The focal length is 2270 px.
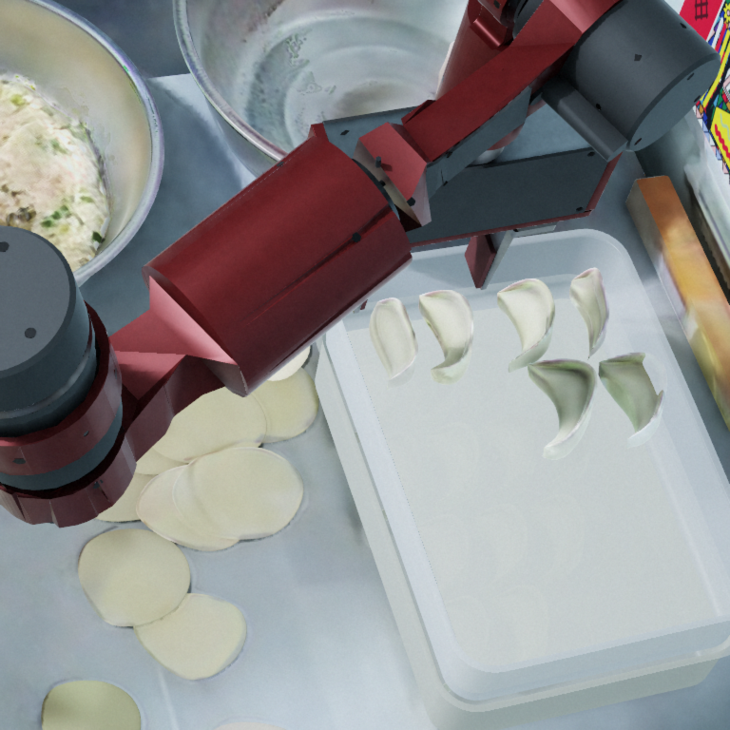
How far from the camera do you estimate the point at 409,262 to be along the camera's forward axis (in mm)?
989

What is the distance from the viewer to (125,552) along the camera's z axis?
1.32 m

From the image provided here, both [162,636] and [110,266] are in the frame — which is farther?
[110,266]

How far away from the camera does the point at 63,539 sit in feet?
4.34

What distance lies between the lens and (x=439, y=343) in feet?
4.55

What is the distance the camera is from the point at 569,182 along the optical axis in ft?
3.92

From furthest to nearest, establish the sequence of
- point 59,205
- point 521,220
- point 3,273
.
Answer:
point 59,205, point 521,220, point 3,273

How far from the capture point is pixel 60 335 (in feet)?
2.74

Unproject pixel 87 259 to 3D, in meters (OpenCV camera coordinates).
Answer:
(-0.172, -0.066, 1.407)

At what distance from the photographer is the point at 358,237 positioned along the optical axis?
0.96m

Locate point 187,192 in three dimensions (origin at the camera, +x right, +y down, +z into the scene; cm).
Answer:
(-11.6, -11.3, 148.8)

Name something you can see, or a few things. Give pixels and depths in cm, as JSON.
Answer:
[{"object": "pale yellow flat slice", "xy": [220, 624], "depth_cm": 130.6}, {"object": "pale curved crescent", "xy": [573, 384], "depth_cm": 136.3}, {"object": "dough wrapper sheet", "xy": [169, 519], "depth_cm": 133.9}, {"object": "steel filling bowl", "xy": [125, 115], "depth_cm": 143.5}, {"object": "creamy white curved wedge", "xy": [393, 324], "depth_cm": 136.4}]

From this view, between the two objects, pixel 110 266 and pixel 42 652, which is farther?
pixel 110 266

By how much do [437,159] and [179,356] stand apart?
0.14 m

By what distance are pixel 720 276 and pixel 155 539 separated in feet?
1.42

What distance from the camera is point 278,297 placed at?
0.95 metres

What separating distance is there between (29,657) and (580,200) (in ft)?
1.31

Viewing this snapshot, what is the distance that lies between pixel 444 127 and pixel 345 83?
582 millimetres
